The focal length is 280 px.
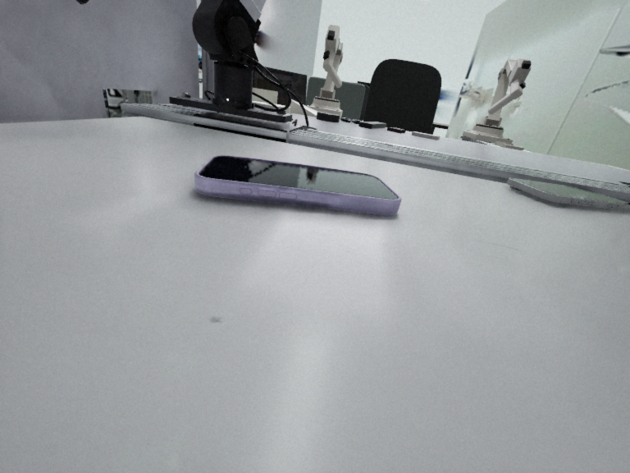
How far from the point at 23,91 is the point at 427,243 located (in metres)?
0.499

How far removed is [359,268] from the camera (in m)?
0.138

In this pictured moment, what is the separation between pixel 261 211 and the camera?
0.184 m

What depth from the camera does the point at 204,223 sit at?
15.6 centimetres

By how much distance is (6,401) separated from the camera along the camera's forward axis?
6.4 cm

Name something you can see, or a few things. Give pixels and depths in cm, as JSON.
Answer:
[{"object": "purple phone case", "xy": [240, 191], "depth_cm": 18.9}]

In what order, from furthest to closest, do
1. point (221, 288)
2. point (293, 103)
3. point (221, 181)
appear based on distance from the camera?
point (293, 103) > point (221, 181) > point (221, 288)

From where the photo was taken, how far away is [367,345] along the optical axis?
0.095 metres

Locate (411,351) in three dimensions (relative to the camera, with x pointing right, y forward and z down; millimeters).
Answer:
(32, 95, 39)

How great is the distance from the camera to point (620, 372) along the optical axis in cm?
10.1

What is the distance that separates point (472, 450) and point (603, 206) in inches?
16.83

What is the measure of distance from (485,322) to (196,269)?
0.121m

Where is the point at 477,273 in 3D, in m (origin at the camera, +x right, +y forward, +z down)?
(0.087, 0.152, 0.020)

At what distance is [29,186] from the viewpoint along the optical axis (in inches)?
6.50

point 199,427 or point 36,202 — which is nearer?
point 199,427

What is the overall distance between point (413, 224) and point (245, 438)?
173mm

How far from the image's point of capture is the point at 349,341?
0.095 m

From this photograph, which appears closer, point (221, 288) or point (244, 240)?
point (221, 288)
